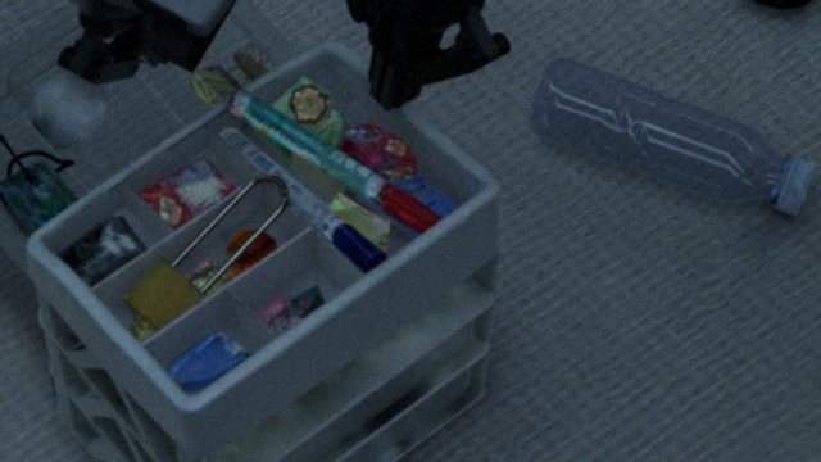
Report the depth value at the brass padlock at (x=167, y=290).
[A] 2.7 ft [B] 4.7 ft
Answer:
B
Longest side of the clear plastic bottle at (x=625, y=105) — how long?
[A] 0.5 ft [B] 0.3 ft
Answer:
A
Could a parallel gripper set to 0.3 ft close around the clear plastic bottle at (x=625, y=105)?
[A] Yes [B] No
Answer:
A
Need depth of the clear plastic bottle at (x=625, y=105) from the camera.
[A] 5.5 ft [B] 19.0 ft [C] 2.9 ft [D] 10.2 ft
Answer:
A
